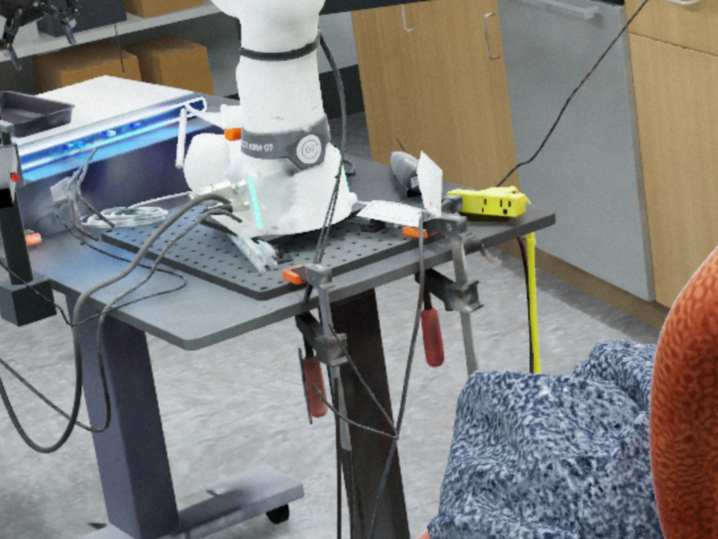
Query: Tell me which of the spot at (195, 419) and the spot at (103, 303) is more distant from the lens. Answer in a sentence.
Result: The spot at (195, 419) is farther.
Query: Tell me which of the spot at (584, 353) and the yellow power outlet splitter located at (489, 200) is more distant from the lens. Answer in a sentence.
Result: The spot at (584, 353) is farther.
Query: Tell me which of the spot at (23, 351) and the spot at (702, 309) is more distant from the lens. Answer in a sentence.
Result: The spot at (23, 351) is farther.
